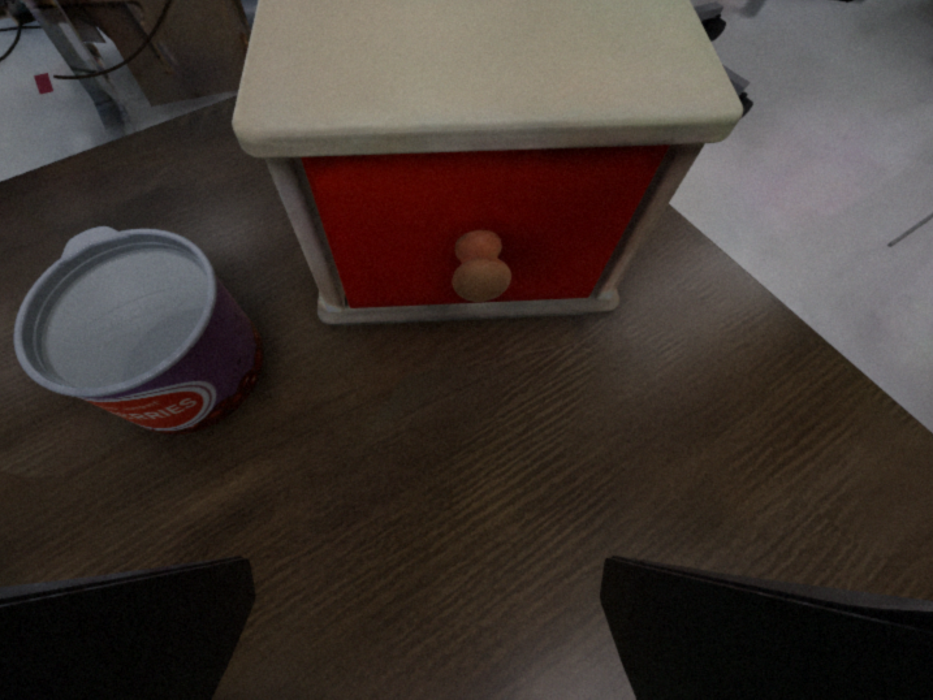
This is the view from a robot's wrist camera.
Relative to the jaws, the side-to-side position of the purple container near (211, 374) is 0.083 m to the left.
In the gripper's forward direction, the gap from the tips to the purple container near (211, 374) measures 0.083 m.
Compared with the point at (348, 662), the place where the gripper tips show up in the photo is higher.
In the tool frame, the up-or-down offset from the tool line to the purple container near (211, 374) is 0.007 m up.
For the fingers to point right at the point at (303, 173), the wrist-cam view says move up.
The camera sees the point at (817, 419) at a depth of 0.203 m.
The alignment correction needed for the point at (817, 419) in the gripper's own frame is 0.164 m to the right and 0.024 m down.
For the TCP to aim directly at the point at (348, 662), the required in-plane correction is 0.029 m to the left and 0.079 m down.
